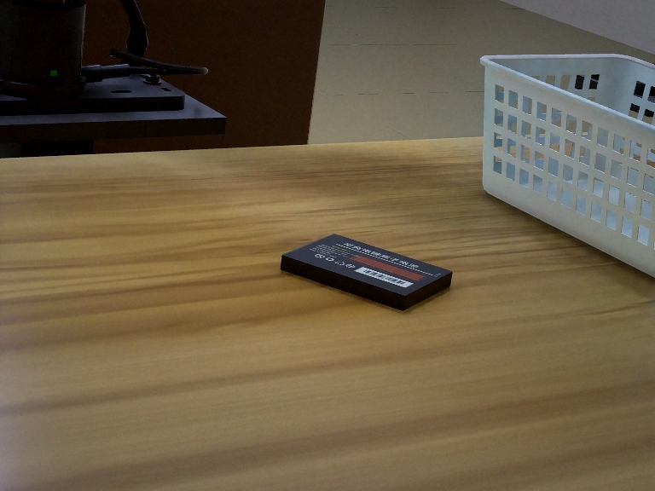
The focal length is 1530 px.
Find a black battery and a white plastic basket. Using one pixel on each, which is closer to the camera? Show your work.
Black battery: at (344, 268), depth ≈ 75.6 cm
White plastic basket: at (580, 208), depth ≈ 92.9 cm
Compare the depths: 75.6 < 92.9
Closer: black battery
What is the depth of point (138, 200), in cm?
84.3
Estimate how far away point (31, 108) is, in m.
0.976
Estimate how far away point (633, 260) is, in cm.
83.7
